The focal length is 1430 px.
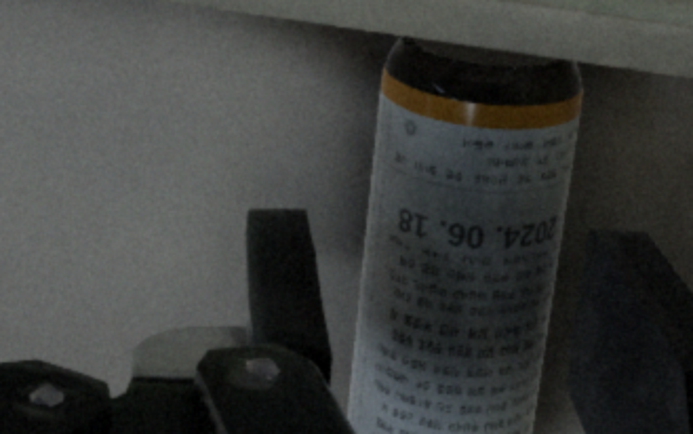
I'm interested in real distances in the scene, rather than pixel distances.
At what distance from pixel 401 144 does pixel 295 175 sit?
0.026m

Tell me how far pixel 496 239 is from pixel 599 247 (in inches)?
0.47

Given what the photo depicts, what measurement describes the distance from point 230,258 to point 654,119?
0.060 metres

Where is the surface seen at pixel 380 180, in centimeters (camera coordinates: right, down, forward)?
(0.4, -0.5, 17.6)

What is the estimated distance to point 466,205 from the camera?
0.555ft

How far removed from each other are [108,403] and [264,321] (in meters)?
0.026

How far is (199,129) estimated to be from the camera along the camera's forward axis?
0.189m

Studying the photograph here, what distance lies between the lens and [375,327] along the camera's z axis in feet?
0.595

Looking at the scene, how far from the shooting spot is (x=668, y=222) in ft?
0.658

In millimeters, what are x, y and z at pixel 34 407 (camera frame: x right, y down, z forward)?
(-26, 16, 117)

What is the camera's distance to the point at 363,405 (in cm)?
18.7

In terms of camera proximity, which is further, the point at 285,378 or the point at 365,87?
the point at 365,87

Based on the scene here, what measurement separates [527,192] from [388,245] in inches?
0.72

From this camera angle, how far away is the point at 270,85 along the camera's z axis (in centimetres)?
18.7

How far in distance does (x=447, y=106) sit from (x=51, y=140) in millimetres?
55

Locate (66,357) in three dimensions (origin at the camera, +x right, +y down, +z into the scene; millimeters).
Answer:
(-39, 20, 201)

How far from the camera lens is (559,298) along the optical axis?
20.4cm

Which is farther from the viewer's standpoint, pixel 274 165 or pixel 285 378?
pixel 274 165

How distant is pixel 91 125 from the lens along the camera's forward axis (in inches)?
7.38

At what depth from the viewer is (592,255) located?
17.0cm
